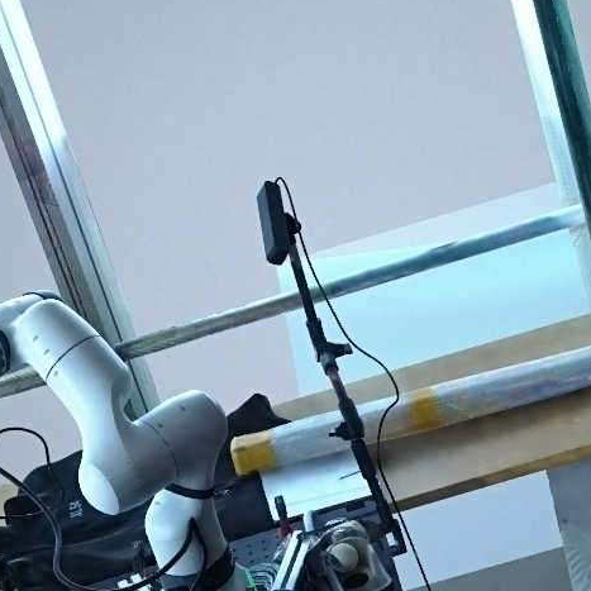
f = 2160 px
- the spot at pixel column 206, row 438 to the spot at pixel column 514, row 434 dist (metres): 0.81
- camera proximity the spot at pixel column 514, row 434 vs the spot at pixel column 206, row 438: spot at pixel column 206, row 438
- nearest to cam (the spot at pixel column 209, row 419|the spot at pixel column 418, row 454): spot at pixel column 209, row 419
